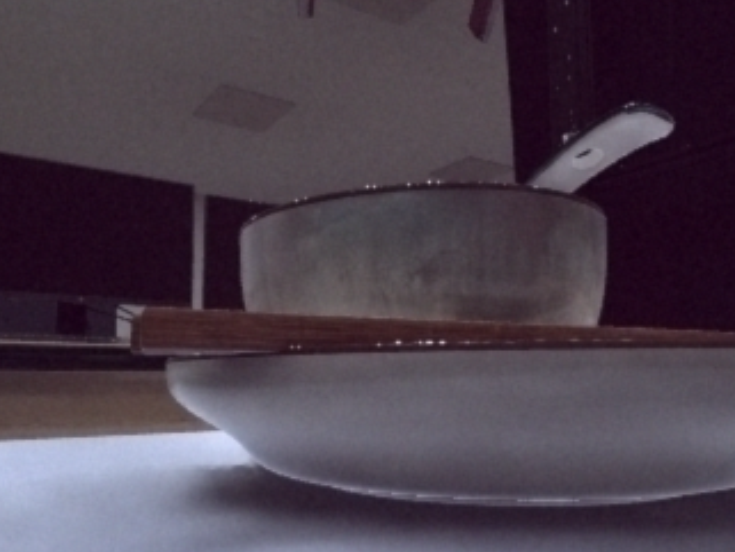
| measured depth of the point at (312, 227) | 17.0 centimetres |
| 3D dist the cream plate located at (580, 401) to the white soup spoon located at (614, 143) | 8.4 centimetres |
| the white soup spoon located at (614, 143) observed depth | 16.2 centimetres |
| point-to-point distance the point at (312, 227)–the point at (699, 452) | 10.1 centimetres |
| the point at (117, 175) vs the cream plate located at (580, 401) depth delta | 170.9 centimetres |
